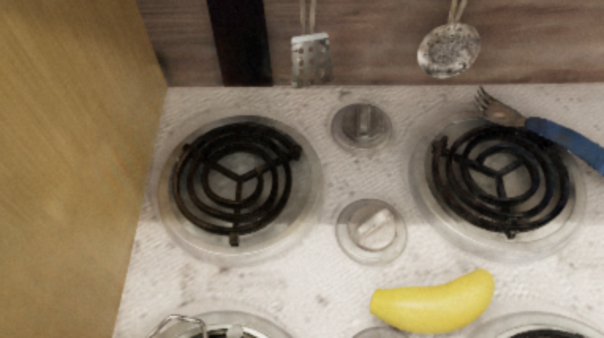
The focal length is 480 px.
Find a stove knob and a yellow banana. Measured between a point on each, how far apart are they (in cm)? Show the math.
Stove knob: at (373, 236), depth ≈ 34.7 cm
Yellow banana: at (429, 304), depth ≈ 29.9 cm
Offset in the image plane ≈ 4.1 cm
Depth offset = 34.7 - 29.9 = 4.8 cm
Total distance = sqrt(offset in the image plane^2 + depth offset^2) = sqrt(4.1^2 + 4.8^2) = 6.3 cm
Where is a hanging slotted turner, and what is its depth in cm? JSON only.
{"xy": [318, 78], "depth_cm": 37.3}
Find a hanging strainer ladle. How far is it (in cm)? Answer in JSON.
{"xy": [443, 29], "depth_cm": 35.5}
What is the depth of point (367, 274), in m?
0.343
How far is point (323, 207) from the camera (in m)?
0.375
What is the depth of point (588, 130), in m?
0.410
